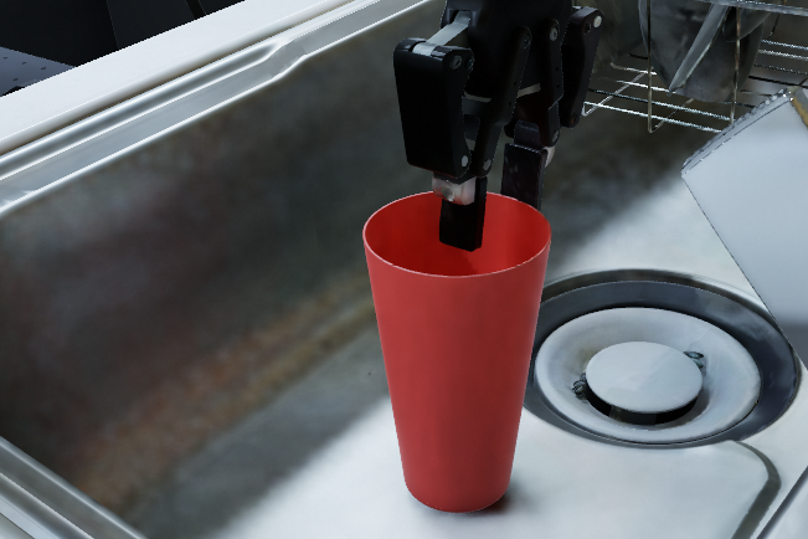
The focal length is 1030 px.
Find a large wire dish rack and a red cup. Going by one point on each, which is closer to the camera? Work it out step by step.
Large wire dish rack: at (806, 13), depth ≈ 60.4 cm
Red cup: at (472, 321), depth ≈ 46.2 cm
Depths: 46.2 < 60.4
Closer to the camera: red cup
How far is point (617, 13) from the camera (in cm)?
80.3
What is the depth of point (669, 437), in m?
0.61
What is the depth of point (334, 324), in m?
0.68
